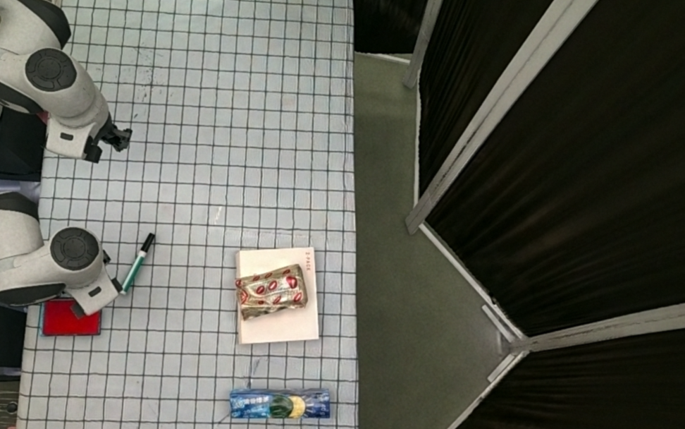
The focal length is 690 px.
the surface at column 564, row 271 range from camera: 1.6 m
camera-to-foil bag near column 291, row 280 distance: 1.5 m
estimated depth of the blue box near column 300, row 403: 1.4 m
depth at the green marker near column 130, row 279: 1.5 m
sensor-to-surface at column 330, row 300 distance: 1.6 m
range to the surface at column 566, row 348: 1.8 m
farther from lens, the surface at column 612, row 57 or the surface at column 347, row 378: the surface at column 347, row 378
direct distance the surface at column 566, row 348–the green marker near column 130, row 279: 1.1 m
